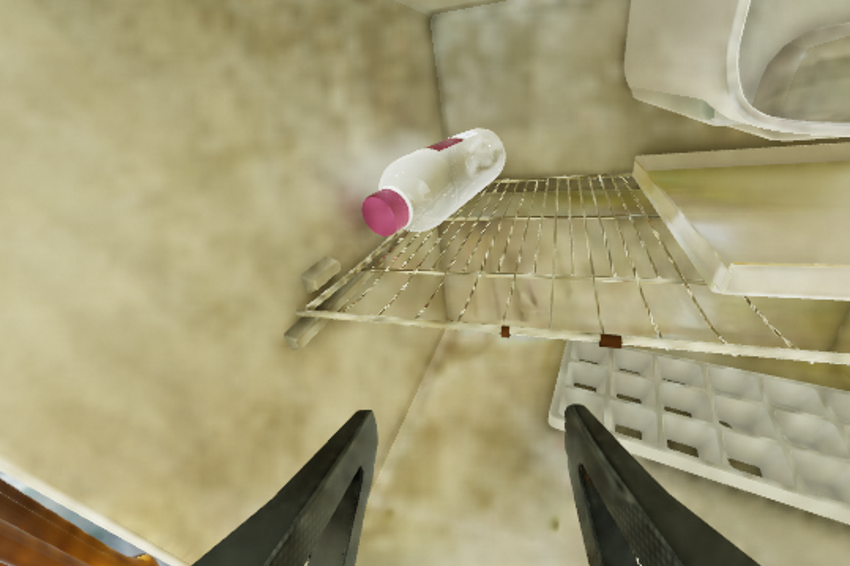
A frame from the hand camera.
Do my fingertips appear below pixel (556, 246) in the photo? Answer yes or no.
yes
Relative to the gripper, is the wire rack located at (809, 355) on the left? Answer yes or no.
no
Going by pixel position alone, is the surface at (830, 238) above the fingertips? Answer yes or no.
yes
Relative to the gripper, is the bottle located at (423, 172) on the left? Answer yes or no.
yes
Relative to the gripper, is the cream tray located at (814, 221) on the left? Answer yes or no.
no
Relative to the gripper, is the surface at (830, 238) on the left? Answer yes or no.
no
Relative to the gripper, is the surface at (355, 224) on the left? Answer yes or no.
yes
